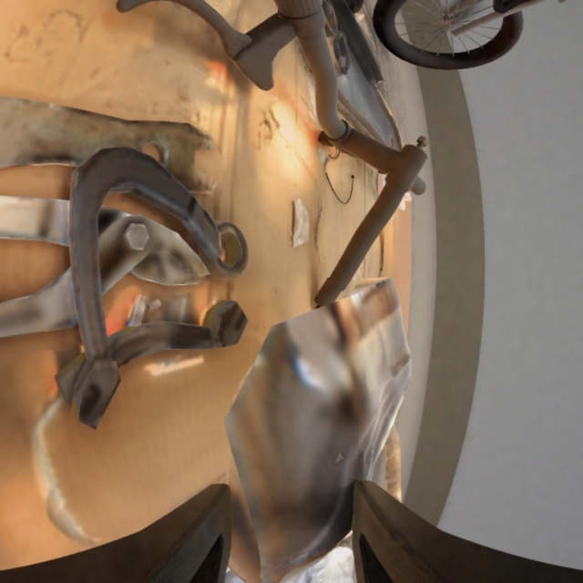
### Is the dark grey curved bracket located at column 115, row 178 on the gripper's right or left side? Answer in JSON.
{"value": "left"}

### How far is it from the fingertips to the small whitish plastic scrap in centimeters? A rough figure will do. Answer in JSON.
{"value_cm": 27}

### Tell me the along-axis distance from the gripper's tips to the dark grey curved bracket. [centimeters] A rough figure will do. Answer in JSON.
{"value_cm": 6}

